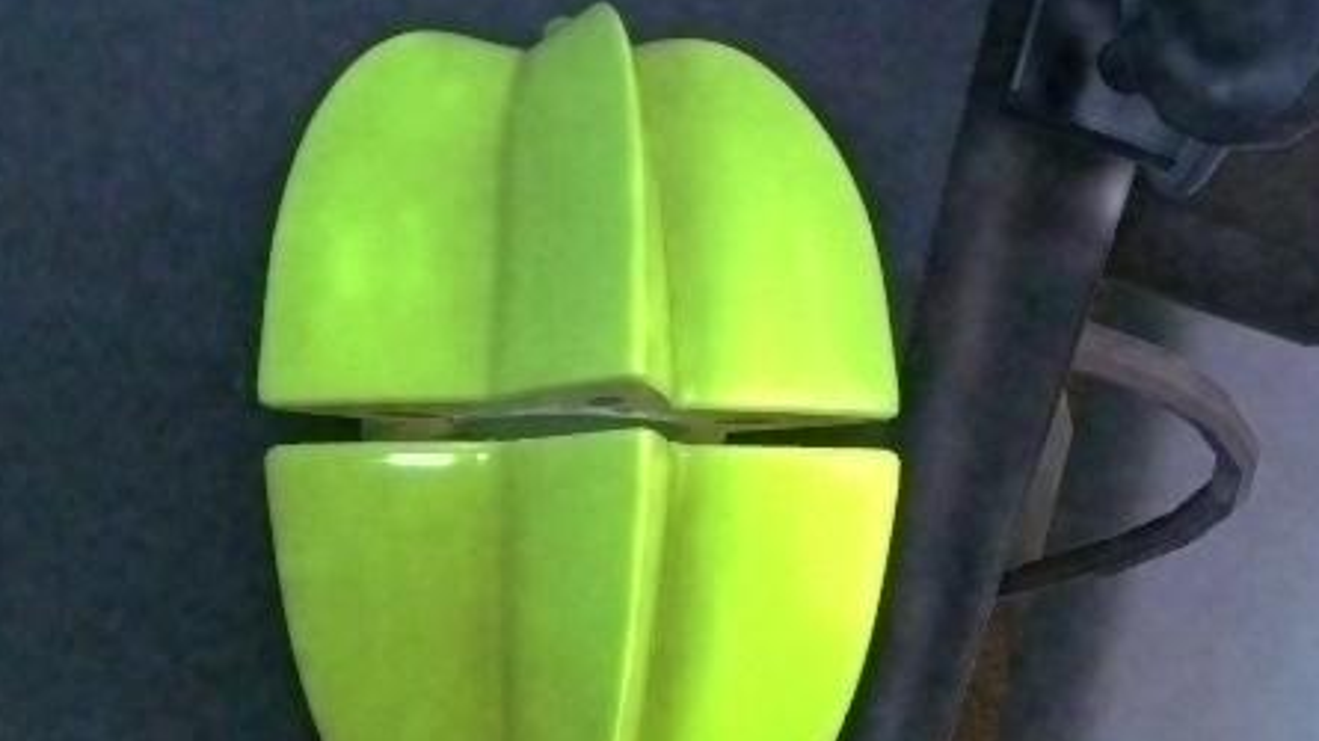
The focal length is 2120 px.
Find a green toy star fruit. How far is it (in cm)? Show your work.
Position in the image: (472, 315)
Edges: (276, 220), (871, 225)
Span in pixels = √((871 - 276)² + (225 - 220)²) = 595 px
Actual span ≈ 4.6 cm
Distance = focal length · actual span / span in pixels = 2120 · 4.6 / 595 = 16.4 cm
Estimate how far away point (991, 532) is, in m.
0.20
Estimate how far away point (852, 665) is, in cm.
16.8
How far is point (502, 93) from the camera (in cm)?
16.1
